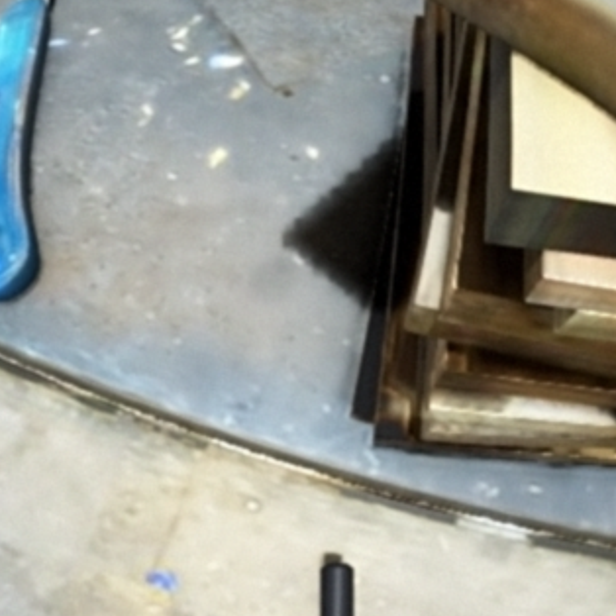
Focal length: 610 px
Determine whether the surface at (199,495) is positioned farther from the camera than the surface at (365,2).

no

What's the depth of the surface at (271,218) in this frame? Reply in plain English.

It's about 8 inches away.

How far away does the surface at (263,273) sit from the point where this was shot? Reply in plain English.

About 8 inches.

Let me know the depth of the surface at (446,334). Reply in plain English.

Depth: 5 inches.

